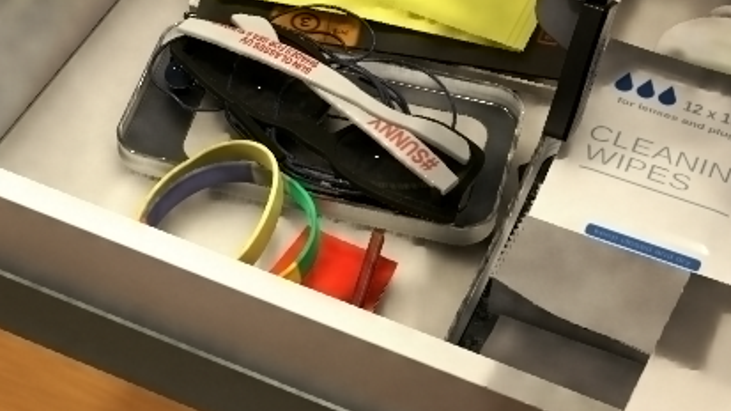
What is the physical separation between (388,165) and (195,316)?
126 millimetres

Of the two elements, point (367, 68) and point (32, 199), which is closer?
point (32, 199)

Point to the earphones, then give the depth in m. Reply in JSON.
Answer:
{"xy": [294, 169], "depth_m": 0.774}

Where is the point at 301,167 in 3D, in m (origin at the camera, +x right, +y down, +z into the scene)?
(-0.025, -0.015, 0.779)

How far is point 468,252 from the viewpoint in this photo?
773 millimetres

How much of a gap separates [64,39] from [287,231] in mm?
130

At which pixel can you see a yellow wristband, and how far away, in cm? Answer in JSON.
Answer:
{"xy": [236, 147], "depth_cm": 76.2}

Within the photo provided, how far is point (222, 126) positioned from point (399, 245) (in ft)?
0.300

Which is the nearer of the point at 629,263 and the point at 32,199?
the point at 32,199

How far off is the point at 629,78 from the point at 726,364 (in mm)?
83

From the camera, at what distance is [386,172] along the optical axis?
777 millimetres

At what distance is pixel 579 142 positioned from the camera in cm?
54.7

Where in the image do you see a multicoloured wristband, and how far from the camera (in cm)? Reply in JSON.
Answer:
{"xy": [169, 193], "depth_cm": 76.1}

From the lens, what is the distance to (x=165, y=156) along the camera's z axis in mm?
793

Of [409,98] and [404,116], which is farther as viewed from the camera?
[409,98]

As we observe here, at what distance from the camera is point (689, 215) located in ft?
1.744

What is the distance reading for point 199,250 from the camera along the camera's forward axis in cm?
68.0

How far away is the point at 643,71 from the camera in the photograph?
56.8 cm

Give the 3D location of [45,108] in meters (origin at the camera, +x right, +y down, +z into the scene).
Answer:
(-0.130, -0.039, 0.810)

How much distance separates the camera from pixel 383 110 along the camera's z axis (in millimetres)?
767
